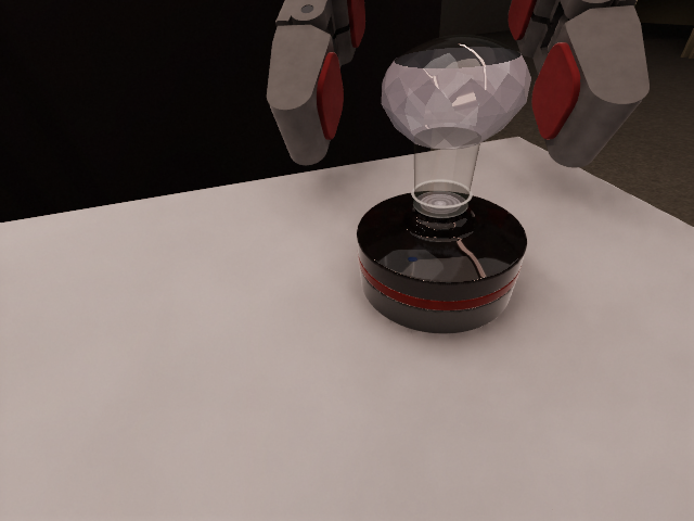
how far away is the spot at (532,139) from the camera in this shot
1785 mm.

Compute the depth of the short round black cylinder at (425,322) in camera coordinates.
101 mm.

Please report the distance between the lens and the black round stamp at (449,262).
94 mm.

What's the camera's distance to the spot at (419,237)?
101 mm.

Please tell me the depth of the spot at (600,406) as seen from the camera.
83 mm.

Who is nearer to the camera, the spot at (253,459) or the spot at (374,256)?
The spot at (253,459).

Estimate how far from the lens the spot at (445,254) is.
95 mm.

